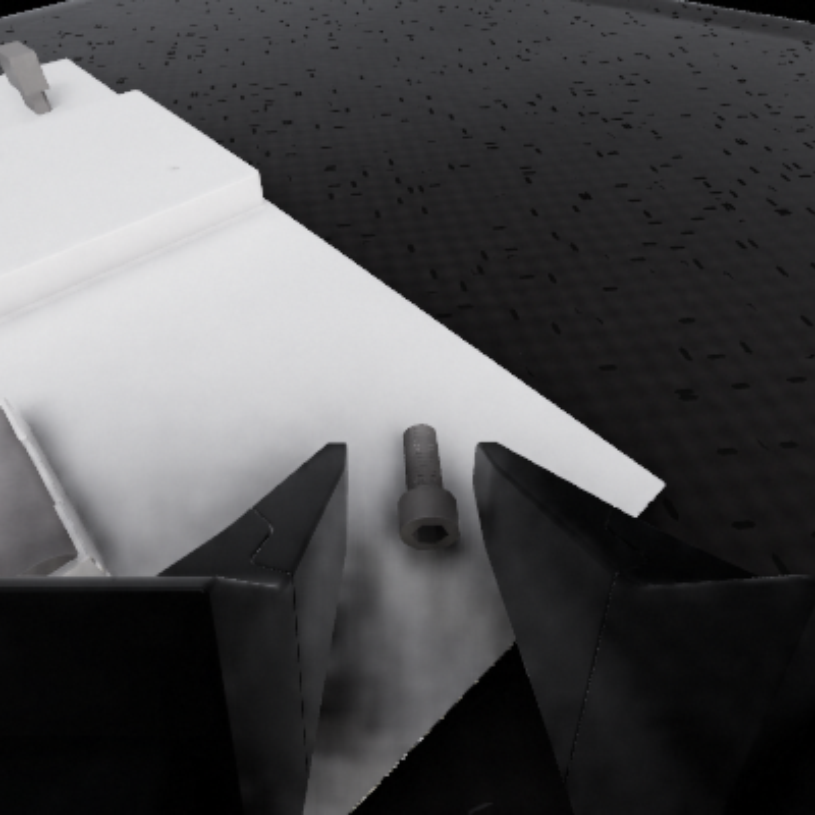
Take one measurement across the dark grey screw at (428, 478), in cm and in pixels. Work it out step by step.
Real size ≈ 2.9 cm
Endpoints: (428, 426), (428, 549)
Size in the image = 549 − 426 = 123 px
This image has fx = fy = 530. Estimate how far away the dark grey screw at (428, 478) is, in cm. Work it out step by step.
Depth = focal length × real size ÷ size in the image = 530 × 2.9 ÷ 123 = 12.5 cm
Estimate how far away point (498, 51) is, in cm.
32.7
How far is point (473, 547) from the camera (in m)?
0.12
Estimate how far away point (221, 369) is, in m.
0.15
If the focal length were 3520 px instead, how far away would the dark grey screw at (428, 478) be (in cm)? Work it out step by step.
Depth = focal length × real size ÷ size in the image = 3520 × 2.9 ÷ 123 = 83.0 cm
